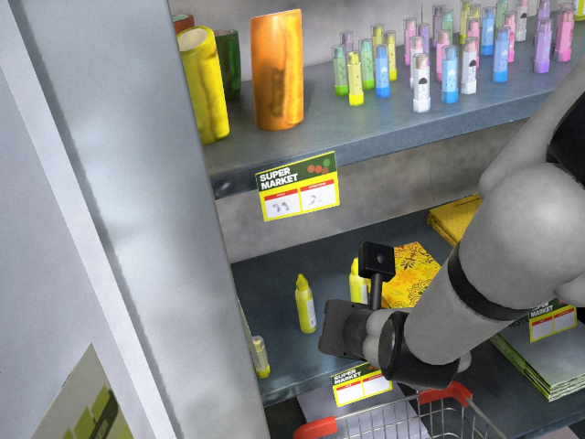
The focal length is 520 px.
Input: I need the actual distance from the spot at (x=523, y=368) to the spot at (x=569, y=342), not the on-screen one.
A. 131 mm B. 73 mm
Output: A
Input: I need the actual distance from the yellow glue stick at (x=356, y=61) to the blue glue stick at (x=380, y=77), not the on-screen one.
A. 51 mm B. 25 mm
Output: A
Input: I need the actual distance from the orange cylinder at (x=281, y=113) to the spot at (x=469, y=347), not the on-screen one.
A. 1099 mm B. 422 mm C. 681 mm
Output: B
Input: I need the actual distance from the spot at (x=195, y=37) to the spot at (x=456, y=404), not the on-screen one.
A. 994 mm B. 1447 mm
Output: A
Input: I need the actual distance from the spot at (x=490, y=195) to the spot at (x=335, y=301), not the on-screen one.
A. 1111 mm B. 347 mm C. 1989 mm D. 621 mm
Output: B
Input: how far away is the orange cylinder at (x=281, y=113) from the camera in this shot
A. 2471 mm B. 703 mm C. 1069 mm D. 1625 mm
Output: B
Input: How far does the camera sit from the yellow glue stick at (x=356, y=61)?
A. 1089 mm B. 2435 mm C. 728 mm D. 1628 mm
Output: C
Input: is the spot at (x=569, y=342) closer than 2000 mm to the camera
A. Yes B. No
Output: A
